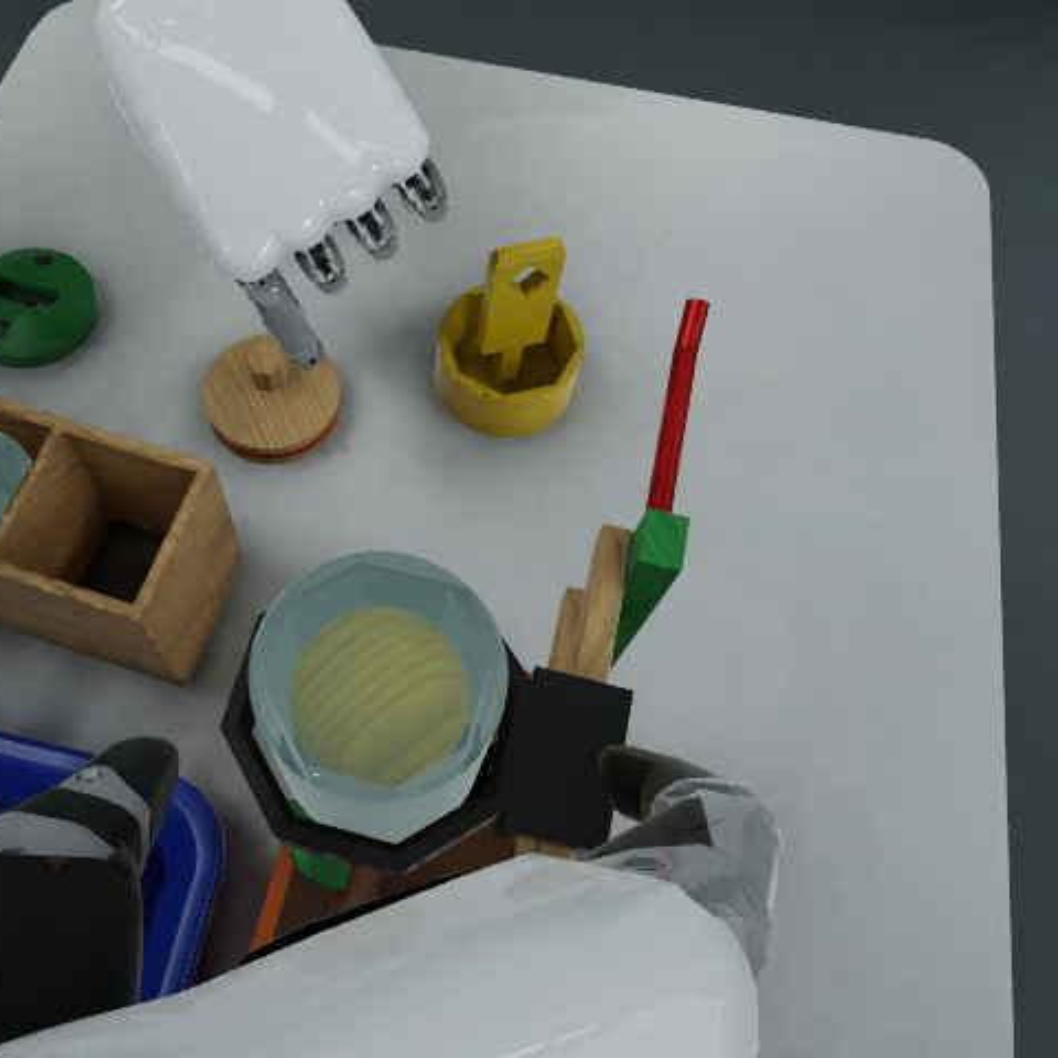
* **range to the yellow octagonal container seen at x=532, y=338:** 44 cm
* **the yellow octagonal container seen at x=532, y=338 width, estimated:** 7 cm
* **farther one between the green lid seen at x=25, y=278 and the clear container seen at x=371, y=679:** The green lid
